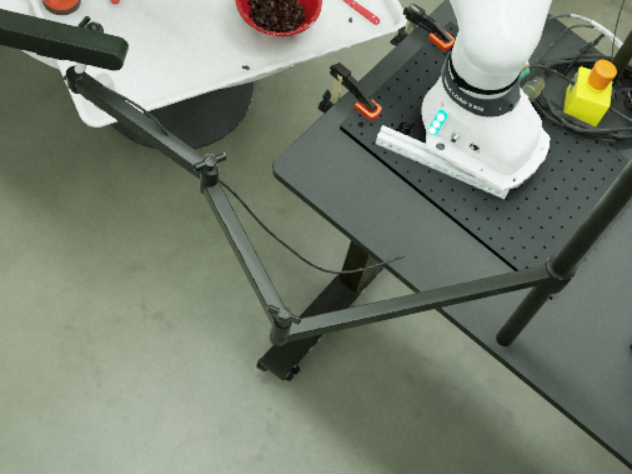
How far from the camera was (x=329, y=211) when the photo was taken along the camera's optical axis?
1.840 metres

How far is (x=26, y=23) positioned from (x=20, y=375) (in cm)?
139.1

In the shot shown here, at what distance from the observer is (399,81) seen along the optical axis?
6.378 ft

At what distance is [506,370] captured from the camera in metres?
2.710

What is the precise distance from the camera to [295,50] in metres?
2.164

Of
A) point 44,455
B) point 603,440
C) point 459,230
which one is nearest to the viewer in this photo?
point 603,440

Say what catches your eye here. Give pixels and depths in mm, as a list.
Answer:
- emergency stop switch (593, 90): 1889 mm

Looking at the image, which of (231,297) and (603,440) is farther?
(231,297)

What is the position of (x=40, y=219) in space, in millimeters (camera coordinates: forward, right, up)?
(2762, -651, 42)

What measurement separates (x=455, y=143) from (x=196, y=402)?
1075mm

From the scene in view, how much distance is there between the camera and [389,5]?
7.271 ft

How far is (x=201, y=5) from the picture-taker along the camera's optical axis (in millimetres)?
2185

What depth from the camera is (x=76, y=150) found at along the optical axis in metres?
2.847

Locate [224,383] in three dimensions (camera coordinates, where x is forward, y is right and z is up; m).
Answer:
(2.635, -0.209, -0.337)

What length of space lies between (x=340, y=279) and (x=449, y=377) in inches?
13.84

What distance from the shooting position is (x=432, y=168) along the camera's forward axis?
1875mm

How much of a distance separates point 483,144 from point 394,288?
3.367 feet

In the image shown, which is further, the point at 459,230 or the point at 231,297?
the point at 231,297
